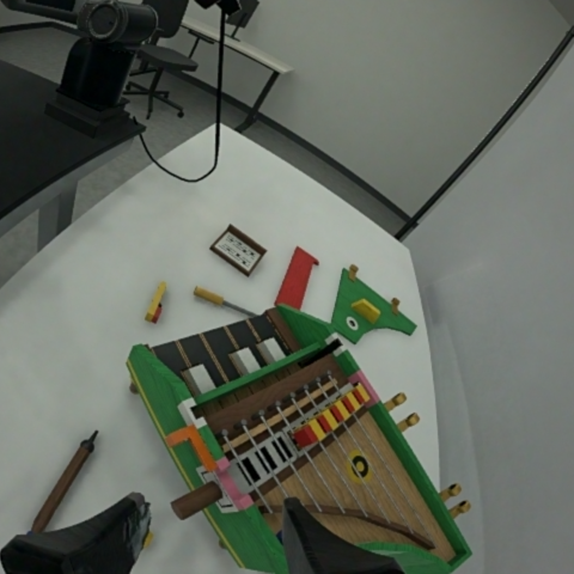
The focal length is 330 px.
fingertip-to-pin distance (cm):
30.9
fingertip-to-brown cylinder located at <195, 498> distance (cm):
6.5
fingertip-to-case distance (cm):
17.8
fingertip-to-prop distance (cm):
17.1
fingertip-to-spot at pixel <368, 529> distance (cm):
17.2
fingertip-to-spot at pixel <282, 372> distance (cm):
19.8
fingertip distance (the spot at pixel <223, 350>) (cm):
17.9
